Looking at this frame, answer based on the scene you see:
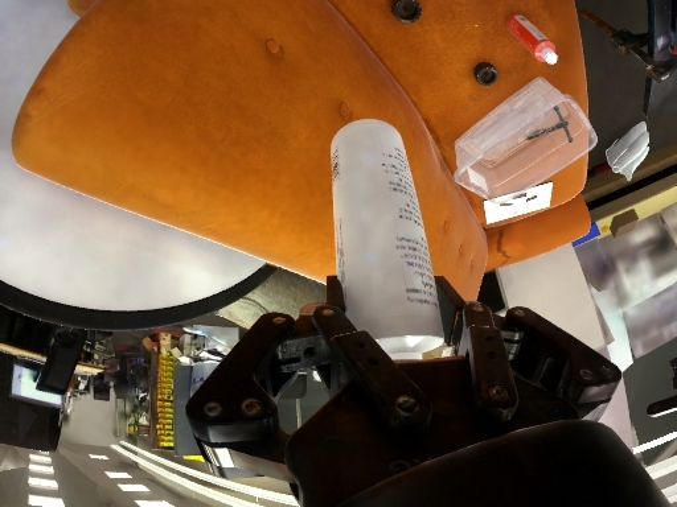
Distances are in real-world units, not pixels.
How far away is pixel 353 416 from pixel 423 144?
2.423 ft

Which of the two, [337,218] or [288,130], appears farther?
[288,130]

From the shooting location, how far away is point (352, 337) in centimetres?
9.6

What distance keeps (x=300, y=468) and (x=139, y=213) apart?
0.42 m

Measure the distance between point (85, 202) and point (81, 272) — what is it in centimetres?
9.9

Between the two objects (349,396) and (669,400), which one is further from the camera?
(669,400)

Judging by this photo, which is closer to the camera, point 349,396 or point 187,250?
point 349,396

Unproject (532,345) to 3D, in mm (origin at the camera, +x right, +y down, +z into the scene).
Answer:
(82, 39, 115)

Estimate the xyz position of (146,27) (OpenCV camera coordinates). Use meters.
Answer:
(-0.221, -0.260, 0.256)

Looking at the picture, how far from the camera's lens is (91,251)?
13.57 inches

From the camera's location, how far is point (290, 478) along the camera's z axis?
2.63 inches

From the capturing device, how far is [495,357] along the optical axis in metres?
0.09

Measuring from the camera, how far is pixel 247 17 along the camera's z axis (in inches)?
13.34

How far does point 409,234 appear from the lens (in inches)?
5.89

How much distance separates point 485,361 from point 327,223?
1.564 feet

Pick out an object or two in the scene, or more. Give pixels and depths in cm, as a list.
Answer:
- clear plastic storage box (504, 151): 89.7 cm
- red bottle (520, 25): 46.9 cm
- dark grey t-shaped handle (559, 126): 72.4 cm
- black ring (485, 81): 64.6 cm
- white rectangular sheet (544, 198): 112.1 cm
- white bottle (390, 210): 15.4 cm

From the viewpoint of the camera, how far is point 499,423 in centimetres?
6.8

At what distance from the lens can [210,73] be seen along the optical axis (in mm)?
330
